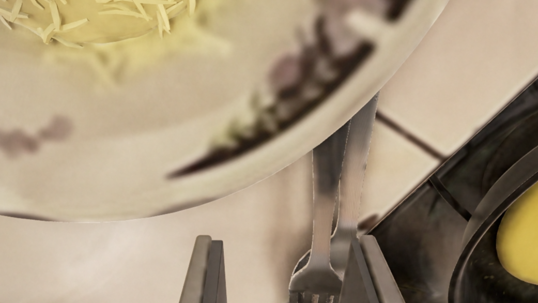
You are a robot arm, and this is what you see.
With the gripper as reference, the silver fork sits to the right.
To line up with the spot at pixel (x=63, y=243), the gripper must shift left.
To be in line with the spot at pixel (x=331, y=166), the fingertips should slide 2.0 cm right.
